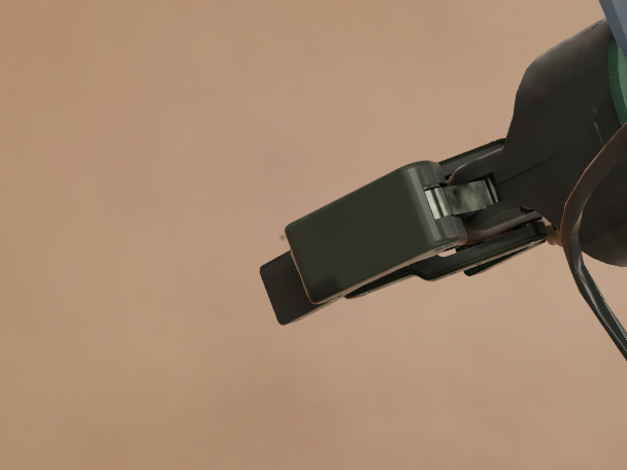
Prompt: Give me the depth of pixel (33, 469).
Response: 4.2 feet

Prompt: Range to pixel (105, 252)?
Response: 4.4 feet

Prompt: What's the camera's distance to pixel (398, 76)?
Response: 4.9 feet

